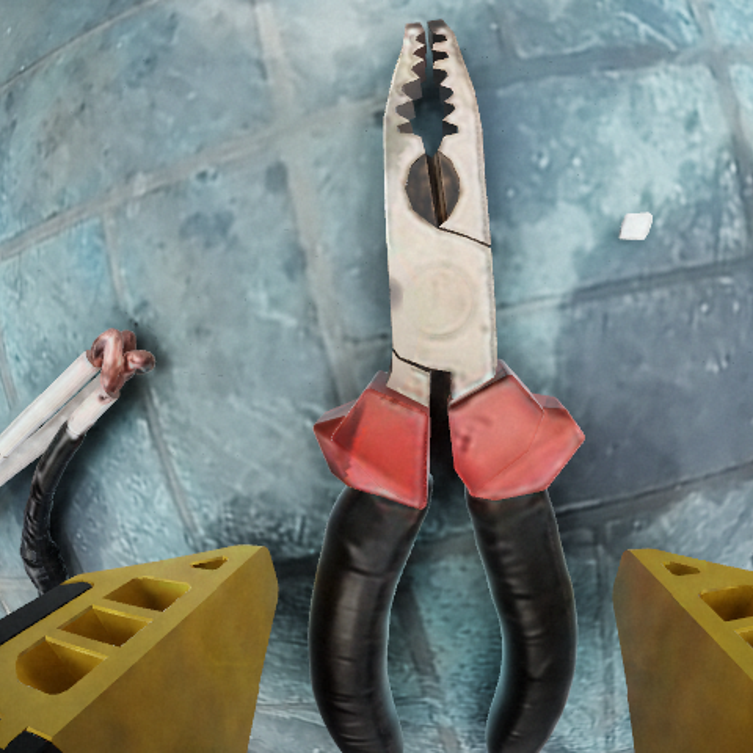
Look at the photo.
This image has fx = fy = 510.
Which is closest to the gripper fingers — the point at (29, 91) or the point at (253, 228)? point at (253, 228)
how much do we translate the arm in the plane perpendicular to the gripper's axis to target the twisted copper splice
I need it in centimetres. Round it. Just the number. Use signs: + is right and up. -6, 4
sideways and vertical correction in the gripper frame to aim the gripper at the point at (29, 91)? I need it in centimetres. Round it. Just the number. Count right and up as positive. -10, 10
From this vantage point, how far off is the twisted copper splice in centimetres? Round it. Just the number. 9
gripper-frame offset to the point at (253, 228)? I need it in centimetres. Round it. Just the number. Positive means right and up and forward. -4, 6, 3
